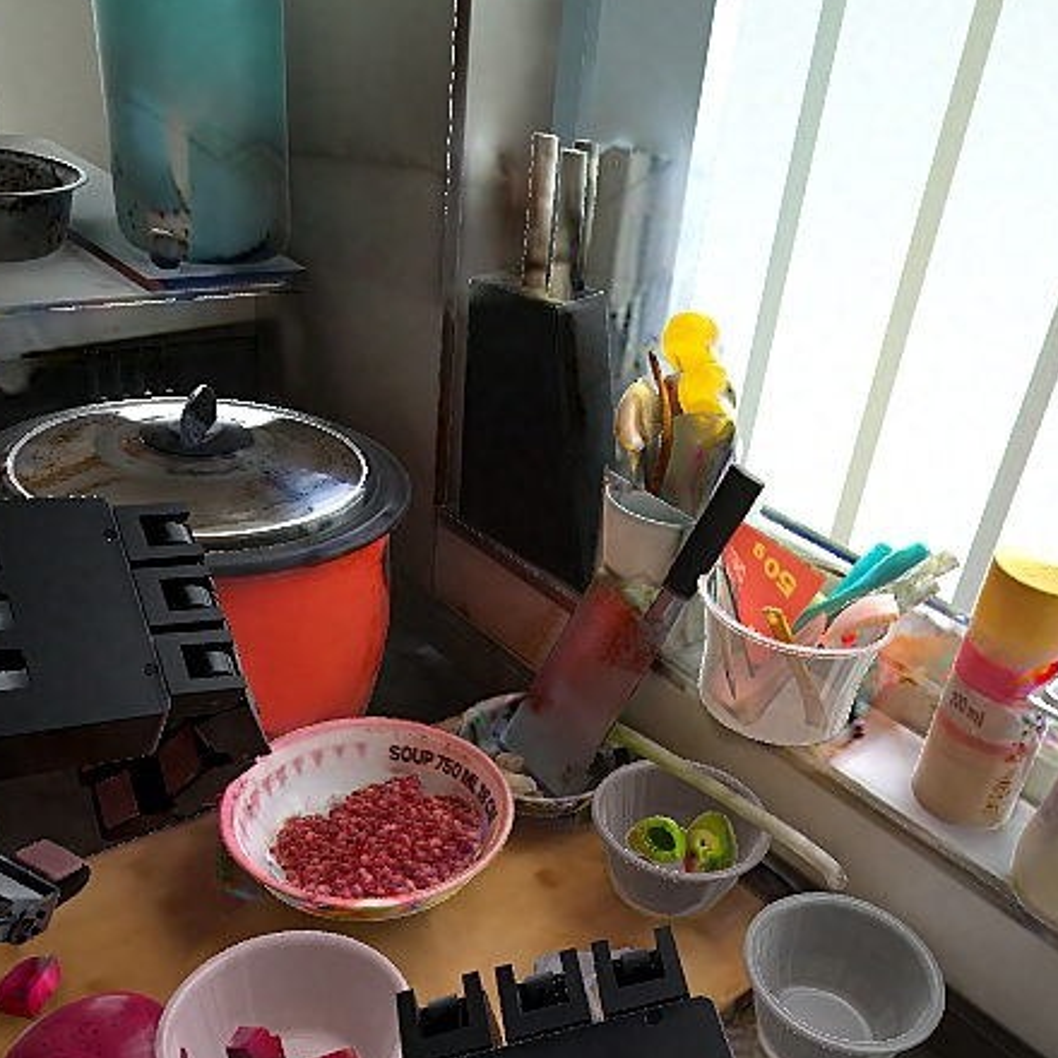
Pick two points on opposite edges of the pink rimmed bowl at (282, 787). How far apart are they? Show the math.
Physical size ≈ 18.0 cm
Edge pixels: (219, 818), (512, 818)
Apparent size = 512 − 219 = 293 px
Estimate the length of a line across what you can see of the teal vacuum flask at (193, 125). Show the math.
Physical size ≈ 13.4 cm
Edge pixels: (106, 129), (285, 122)
Apparent size = √((285 − 106)² + (129 − 122)²) = 179 px
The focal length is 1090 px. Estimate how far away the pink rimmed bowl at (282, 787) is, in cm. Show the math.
Distance from the camera = focal length × physical size ÷ apparent size = 1090 × 18.0 ÷ 293 = 67.0 cm
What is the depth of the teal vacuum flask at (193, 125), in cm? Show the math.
Distance from the camera = focal length × physical size ÷ apparent size = 1090 × 13.4 ÷ 179 = 81.6 cm
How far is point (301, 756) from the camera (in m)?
0.75
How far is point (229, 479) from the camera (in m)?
0.71
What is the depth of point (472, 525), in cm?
92.2
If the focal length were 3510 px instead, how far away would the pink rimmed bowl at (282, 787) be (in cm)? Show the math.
Distance from the camera = focal length × physical size ÷ apparent size = 3510 × 18.0 ÷ 293 = 215.6 cm
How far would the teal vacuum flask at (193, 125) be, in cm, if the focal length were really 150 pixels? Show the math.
Distance from the camera = focal length × physical size ÷ apparent size = 150 × 13.4 ÷ 179 = 11.2 cm
